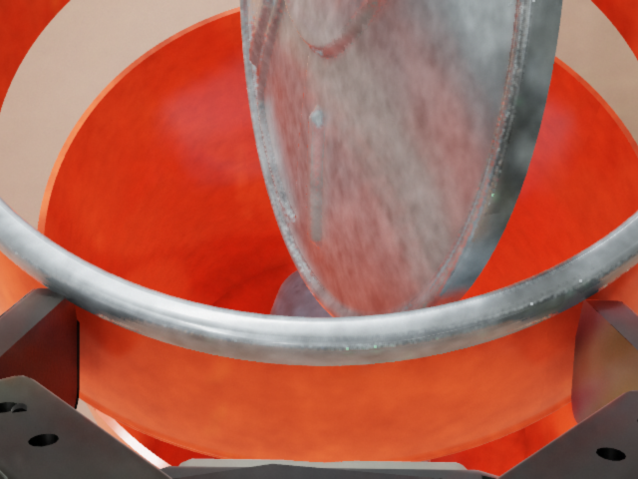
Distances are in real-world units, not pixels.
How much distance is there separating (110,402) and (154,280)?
0.21 meters

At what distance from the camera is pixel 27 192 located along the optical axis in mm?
461

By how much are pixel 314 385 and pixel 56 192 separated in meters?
0.14

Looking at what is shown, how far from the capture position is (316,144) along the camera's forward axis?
0.585 ft

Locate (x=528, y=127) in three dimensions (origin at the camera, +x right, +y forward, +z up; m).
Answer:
(0.029, 0.119, 0.015)

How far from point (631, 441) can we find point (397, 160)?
7.9 centimetres

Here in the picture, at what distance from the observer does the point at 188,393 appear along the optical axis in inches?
5.86

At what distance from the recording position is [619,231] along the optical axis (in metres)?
0.14

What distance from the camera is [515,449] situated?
1.244 ft

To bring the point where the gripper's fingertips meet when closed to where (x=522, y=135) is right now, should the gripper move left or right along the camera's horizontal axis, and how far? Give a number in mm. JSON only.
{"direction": "right", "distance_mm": 25}

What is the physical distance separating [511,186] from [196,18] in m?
0.44

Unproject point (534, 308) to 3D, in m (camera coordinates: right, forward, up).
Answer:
(0.033, 0.133, -0.011)

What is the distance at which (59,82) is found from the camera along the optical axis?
502 millimetres

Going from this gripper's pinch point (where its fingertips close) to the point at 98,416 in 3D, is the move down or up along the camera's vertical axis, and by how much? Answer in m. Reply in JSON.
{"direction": "down", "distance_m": 0.027}

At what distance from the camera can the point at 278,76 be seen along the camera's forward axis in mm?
209

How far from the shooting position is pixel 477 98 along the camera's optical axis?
126 millimetres

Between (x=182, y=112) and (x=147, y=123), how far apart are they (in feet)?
0.06

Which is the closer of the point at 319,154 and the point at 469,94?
the point at 469,94

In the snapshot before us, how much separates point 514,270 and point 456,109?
253 millimetres

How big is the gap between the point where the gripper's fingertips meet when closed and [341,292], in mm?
26

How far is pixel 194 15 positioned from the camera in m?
0.53

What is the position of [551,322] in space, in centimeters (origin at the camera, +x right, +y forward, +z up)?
(3.9, 14.5, -1.4)

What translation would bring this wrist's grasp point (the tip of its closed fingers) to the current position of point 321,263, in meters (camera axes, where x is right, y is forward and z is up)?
(-0.002, 0.034, 0.012)

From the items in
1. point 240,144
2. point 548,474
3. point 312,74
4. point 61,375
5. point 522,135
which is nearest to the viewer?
point 548,474

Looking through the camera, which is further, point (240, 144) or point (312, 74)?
point (240, 144)

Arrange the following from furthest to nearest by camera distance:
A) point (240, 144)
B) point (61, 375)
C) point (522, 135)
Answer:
point (240, 144) → point (61, 375) → point (522, 135)
